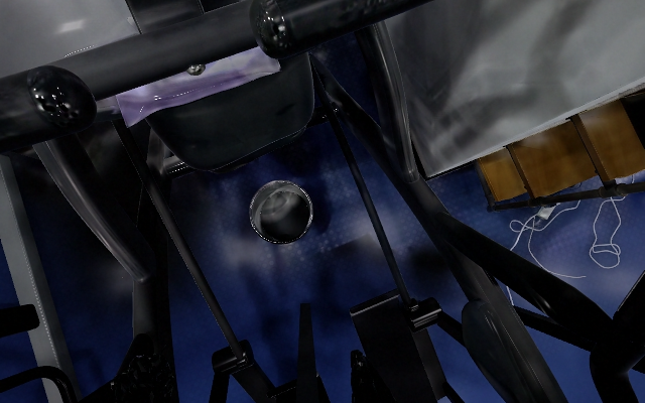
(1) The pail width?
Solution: 0.24 metres.
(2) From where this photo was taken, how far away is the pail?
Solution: 1.41 metres.
